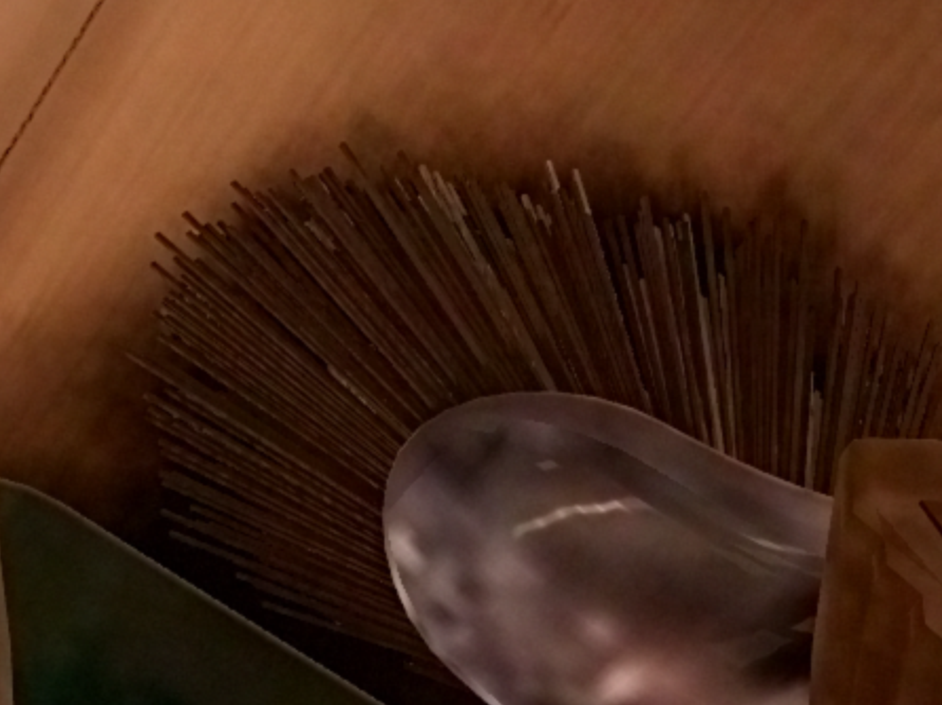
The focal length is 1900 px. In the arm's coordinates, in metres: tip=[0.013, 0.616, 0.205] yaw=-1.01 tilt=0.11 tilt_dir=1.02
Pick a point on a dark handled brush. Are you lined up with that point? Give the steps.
Dark handled brush: pixel (693, 649)
Spot straight below the gripper: (440, 20)
Gap right in the image ≈ 0.027 m
Gap up in the image ≈ -0.050 m
Image right, in the arm's axes = (cos(yaw), sin(yaw)) = (cos(-1.01), sin(-1.01)) = (0.532, -0.847)
Image up, in the arm's axes = (-sin(yaw), cos(yaw)) = (0.847, 0.532)
Move = gap right * image right + gap up * image up = 0.027 * (0.532, -0.847) + (-0.050) * (0.847, 0.532) = (-0.028, -0.049) m
New position = tip + move = (0.013, 0.616) + (-0.028, -0.049) = (-0.015, 0.567) m
Length of the move = sqrt((-0.028)^2 + (-0.049)^2) = 0.056 m
Lined up (within 0.02 m)? 0.056 >= 0.02, so no
